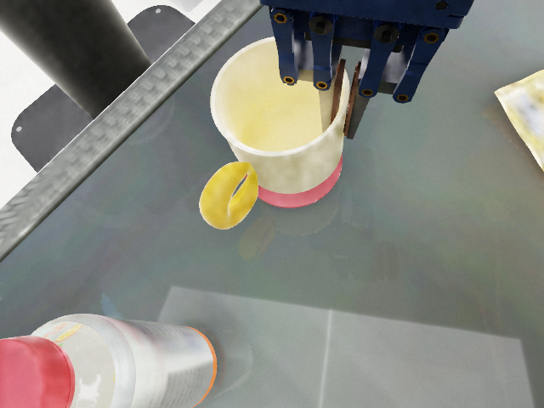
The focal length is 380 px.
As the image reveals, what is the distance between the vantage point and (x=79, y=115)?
847mm

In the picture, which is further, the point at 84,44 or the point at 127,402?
the point at 84,44

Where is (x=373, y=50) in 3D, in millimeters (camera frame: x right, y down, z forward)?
(46, -70, 174)

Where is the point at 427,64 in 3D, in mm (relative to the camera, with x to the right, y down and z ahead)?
(71, -64, 174)

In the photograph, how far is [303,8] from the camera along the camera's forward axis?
0.16 metres

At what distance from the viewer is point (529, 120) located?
31.3 centimetres

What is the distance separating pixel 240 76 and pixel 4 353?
0.22m

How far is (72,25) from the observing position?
530mm

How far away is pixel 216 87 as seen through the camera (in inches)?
10.24

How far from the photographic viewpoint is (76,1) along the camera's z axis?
0.52 m

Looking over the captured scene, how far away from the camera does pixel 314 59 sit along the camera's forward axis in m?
0.19

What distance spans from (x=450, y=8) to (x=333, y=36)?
0.05m

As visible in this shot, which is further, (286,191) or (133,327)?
(286,191)

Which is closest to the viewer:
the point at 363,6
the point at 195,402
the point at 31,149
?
the point at 363,6

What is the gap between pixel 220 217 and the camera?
0.25 meters

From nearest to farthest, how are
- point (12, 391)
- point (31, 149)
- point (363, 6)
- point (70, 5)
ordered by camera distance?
point (12, 391) → point (363, 6) → point (70, 5) → point (31, 149)

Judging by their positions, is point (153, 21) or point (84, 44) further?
point (153, 21)

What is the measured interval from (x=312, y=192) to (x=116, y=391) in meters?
0.21

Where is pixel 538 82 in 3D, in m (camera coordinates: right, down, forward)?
(0.224, -0.102, 0.321)

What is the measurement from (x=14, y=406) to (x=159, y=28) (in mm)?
931

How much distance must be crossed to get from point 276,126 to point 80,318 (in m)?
0.22

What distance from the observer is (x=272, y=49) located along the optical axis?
0.27 metres

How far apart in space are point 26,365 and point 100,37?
565 millimetres
